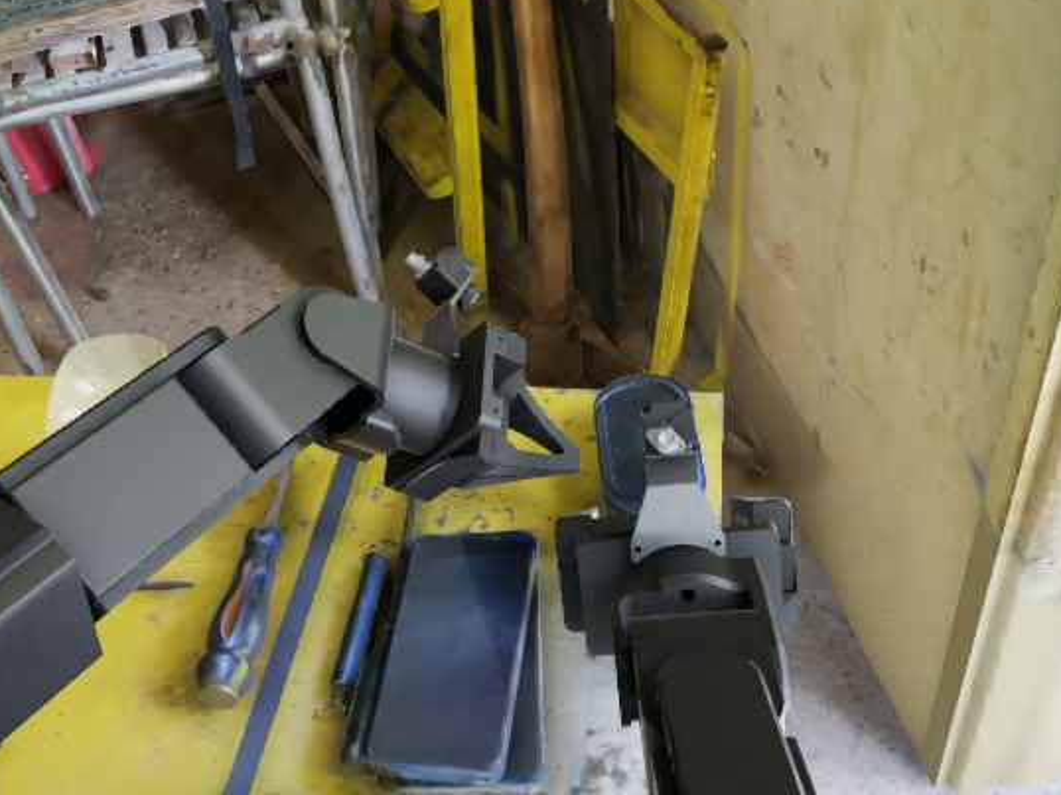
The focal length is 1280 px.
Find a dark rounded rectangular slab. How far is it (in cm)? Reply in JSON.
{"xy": [480, 608], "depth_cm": 71.0}
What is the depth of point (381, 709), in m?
0.677
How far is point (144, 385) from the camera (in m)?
0.603
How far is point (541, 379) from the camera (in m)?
1.443
